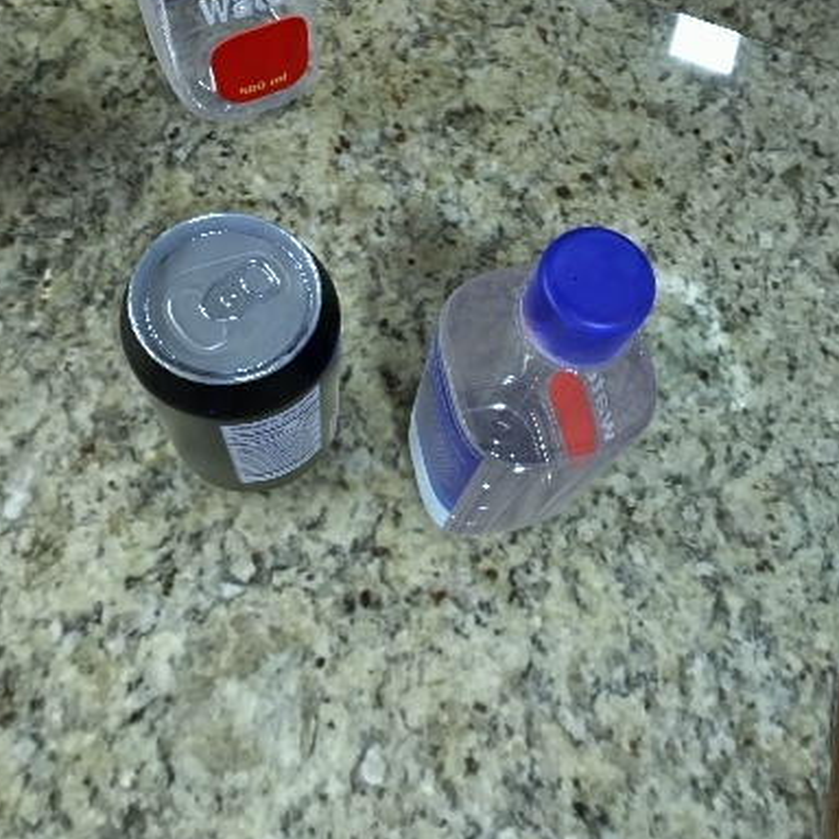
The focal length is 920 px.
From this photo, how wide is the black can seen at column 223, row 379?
Close to 6.3 centimetres.
